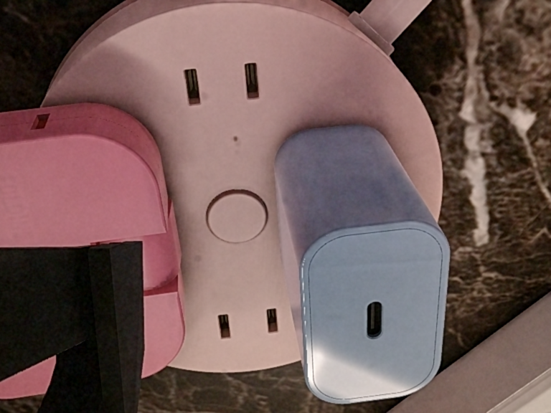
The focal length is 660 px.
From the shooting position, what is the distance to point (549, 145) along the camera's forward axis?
0.191 meters

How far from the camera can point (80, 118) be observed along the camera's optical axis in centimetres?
13.1

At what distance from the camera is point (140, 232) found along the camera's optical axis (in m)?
0.137

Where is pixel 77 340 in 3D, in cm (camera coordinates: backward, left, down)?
(-6.6, 2.0, 1.3)

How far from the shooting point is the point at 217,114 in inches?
5.68

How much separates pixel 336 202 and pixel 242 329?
0.223 feet

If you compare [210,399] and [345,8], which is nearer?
[345,8]

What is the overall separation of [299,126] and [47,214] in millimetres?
57

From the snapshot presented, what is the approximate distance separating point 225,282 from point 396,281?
0.059m

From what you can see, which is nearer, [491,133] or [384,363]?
[384,363]

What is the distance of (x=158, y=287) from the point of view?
0.484 feet

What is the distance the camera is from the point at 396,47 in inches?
6.75

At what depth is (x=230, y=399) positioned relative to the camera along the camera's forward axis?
0.227 meters

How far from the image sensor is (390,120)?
149 millimetres

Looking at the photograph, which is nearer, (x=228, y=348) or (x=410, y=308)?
(x=410, y=308)

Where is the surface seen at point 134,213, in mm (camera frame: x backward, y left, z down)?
(-135, 29, 1)
